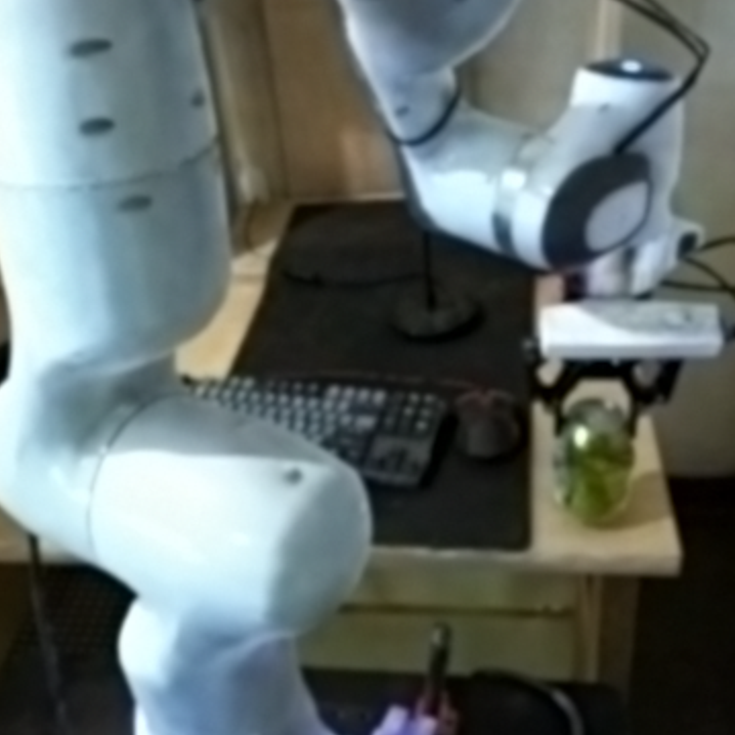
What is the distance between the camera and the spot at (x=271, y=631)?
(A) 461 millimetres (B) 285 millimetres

A

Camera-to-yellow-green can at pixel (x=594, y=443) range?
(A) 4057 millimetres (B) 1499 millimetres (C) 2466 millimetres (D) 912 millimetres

D

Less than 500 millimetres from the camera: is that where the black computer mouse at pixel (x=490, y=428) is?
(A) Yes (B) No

B

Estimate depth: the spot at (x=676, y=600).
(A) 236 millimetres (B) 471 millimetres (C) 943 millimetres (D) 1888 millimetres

D

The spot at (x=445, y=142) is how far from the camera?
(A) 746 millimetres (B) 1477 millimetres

A

